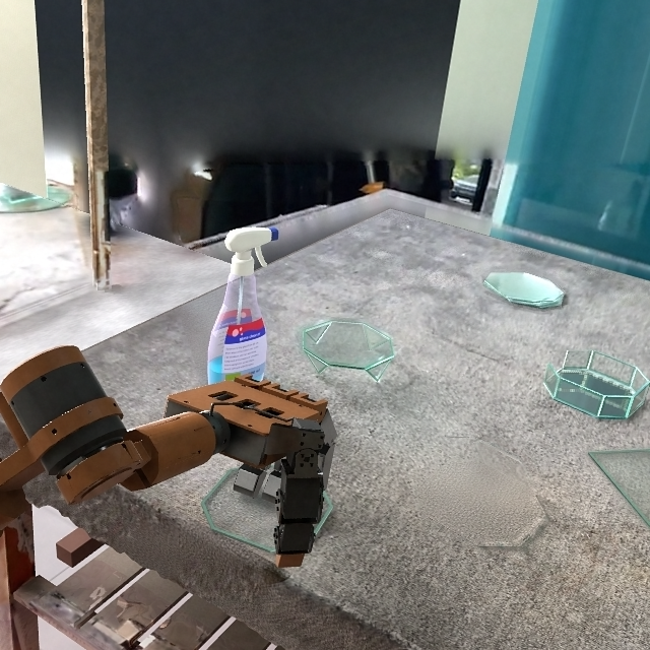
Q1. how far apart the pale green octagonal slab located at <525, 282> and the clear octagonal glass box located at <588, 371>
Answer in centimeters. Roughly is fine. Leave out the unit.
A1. 36

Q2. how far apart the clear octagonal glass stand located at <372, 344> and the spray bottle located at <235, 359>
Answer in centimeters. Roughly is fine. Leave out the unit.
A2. 25

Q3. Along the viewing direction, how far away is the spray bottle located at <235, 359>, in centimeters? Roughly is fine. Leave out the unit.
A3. 112

